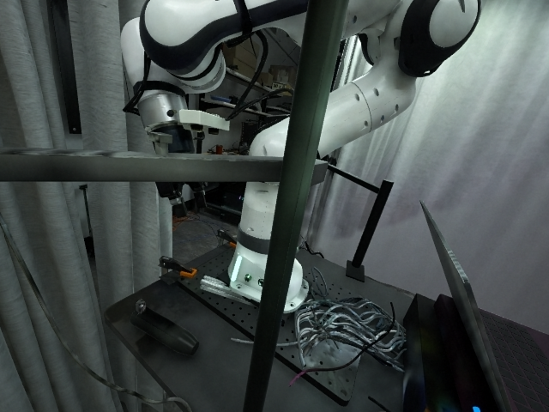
<question>Find the depth of the spot at x=372, y=27. [centimeters]</question>
<answer>The camera is 40 centimetres from the spot at x=372, y=27.</answer>
<question>Which of the spot at x=540, y=341 and the black box at x=426, y=391 is at the greater distance from the camera?</question>
<answer>I think the spot at x=540, y=341.</answer>
<question>Distance from the black box at x=426, y=391 to the black cylinder at x=141, y=318 (centimeters)?</question>
<answer>Best guess: 51 centimetres.</answer>
<question>Need depth of the spot at x=38, y=57 from the camera. [centimeters]</question>
<answer>The spot at x=38, y=57 sits about 41 centimetres away.</answer>
<question>Please verify whether the lens is less than 90 centimetres from the black cylinder at x=141, y=318.</question>
<answer>yes</answer>
<question>In terms of distance to the camera, which is greater: the spot at x=196, y=247 or the spot at x=17, y=43?</question>
<answer>I think the spot at x=196, y=247.</answer>
